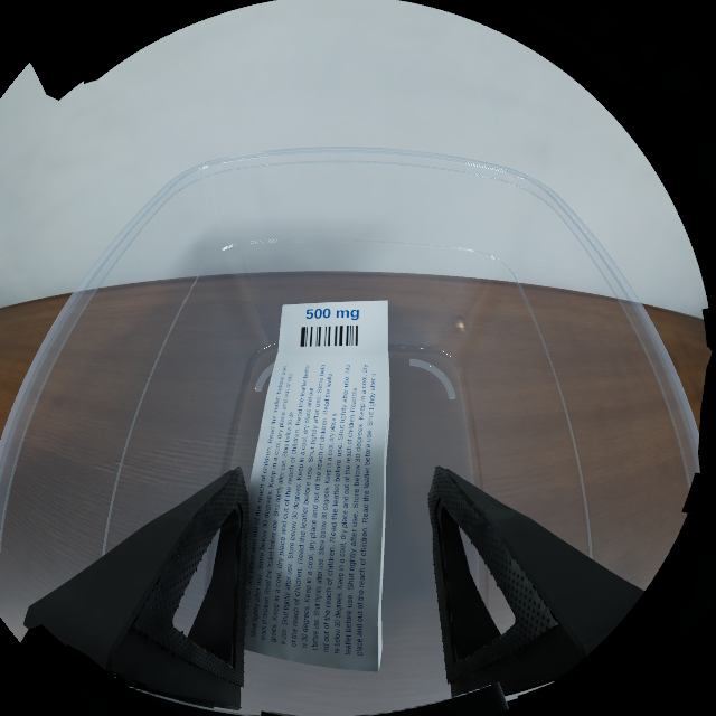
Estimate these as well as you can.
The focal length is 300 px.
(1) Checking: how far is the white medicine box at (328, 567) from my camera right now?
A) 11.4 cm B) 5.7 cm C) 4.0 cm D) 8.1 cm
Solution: D
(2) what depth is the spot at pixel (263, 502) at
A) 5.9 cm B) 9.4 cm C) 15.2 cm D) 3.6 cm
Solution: B
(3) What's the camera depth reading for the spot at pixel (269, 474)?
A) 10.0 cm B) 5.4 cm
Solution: A
